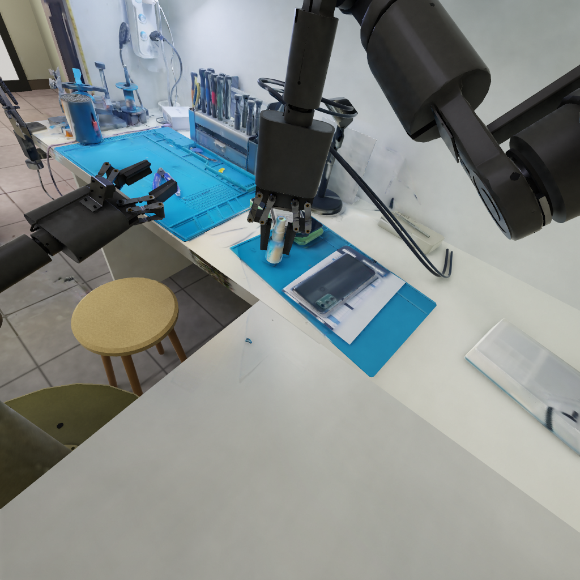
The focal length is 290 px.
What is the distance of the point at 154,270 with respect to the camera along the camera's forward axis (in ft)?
4.531

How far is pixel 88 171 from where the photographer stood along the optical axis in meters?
0.647

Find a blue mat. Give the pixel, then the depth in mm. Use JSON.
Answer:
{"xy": [371, 343], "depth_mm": 460}

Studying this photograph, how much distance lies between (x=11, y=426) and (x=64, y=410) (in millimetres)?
381

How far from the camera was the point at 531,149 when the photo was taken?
182 mm

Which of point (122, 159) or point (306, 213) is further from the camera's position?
point (122, 159)

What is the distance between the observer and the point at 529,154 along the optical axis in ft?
0.616

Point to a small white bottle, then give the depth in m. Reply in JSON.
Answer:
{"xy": [271, 257], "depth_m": 0.518}

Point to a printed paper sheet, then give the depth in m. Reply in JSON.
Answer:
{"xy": [362, 303], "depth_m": 0.512}

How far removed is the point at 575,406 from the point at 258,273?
1.696 feet

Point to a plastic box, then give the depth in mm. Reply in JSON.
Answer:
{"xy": [533, 364], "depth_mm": 450}

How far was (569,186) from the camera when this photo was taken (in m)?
0.172

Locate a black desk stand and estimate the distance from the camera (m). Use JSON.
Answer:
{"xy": [340, 115], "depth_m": 0.465}

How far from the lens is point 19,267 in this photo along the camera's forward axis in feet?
1.242

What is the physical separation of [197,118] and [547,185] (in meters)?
0.826

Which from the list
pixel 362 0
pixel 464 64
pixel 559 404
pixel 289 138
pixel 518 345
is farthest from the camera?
pixel 518 345

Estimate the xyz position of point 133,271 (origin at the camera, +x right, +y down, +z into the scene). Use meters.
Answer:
(-0.694, -0.084, 1.281)

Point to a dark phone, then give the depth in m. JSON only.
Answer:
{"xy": [328, 294], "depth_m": 0.501}

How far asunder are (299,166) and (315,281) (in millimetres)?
202

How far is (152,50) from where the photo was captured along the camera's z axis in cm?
84.4

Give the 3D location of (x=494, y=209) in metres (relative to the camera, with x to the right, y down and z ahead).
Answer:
(0.149, -0.058, 0.210)

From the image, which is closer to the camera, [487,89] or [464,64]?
[464,64]

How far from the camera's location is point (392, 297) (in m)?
0.541
